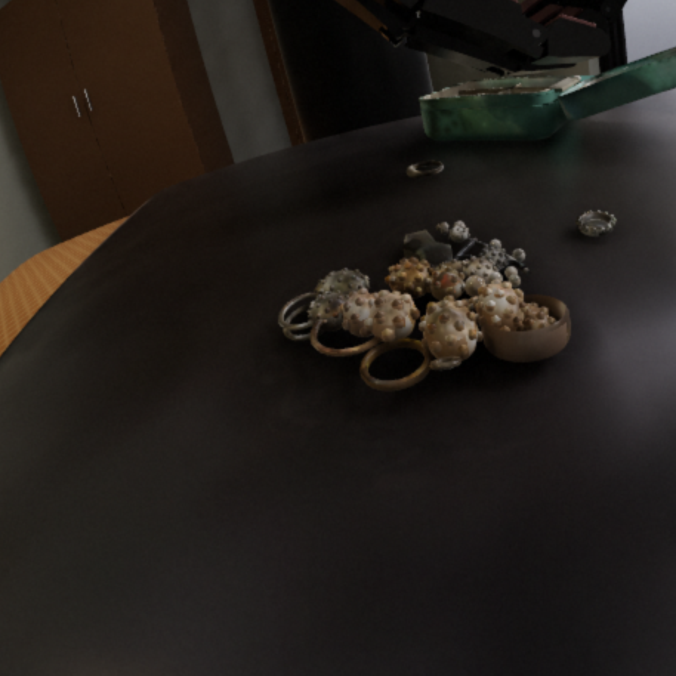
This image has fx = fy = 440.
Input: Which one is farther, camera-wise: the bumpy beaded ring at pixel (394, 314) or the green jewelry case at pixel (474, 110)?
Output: The green jewelry case
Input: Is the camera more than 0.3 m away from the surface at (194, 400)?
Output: No
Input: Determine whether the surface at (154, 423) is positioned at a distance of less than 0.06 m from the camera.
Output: No
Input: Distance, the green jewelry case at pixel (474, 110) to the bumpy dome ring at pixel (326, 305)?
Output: 0.194 m
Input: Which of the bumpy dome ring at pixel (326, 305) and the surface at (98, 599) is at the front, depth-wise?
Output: The surface at (98, 599)
